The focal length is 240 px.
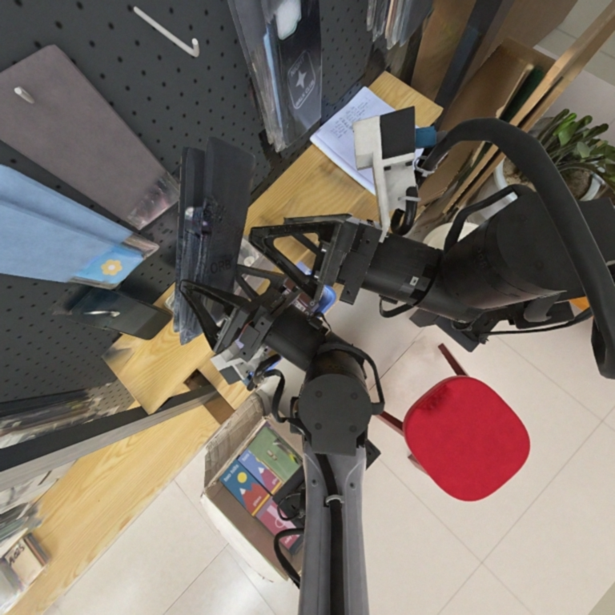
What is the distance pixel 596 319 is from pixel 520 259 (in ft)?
0.130

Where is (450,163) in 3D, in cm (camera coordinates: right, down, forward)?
(37.9, -38.1, 63.0)

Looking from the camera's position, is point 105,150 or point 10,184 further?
point 105,150

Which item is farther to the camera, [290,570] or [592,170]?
[592,170]

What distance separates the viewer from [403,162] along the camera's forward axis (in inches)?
7.34

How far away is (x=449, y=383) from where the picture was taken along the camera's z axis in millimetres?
618

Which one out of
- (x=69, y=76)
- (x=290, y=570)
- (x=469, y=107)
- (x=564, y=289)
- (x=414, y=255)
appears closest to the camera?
(x=564, y=289)

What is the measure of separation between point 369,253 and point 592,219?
0.118 m

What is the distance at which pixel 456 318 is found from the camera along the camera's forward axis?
8.45 inches

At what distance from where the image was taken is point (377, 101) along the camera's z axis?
0.549 metres

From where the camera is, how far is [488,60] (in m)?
0.423

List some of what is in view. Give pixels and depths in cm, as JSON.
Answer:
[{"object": "hanging blue cases", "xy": [45, 226], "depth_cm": 26.5}, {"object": "red stool", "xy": [480, 424], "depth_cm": 59.7}, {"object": "bagged case", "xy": [118, 174], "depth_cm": 30.5}, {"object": "cardboard box", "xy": [233, 527], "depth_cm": 75.8}, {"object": "dark cases", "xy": [202, 179], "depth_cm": 21.2}]

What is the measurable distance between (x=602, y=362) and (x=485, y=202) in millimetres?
112

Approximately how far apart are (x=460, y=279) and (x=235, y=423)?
2.946 feet

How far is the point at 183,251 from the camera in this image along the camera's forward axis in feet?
0.745

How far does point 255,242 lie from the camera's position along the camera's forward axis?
20.0 centimetres

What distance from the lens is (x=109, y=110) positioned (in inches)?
10.16

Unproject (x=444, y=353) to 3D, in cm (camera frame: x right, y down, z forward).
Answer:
(47.2, 15.8, 81.6)
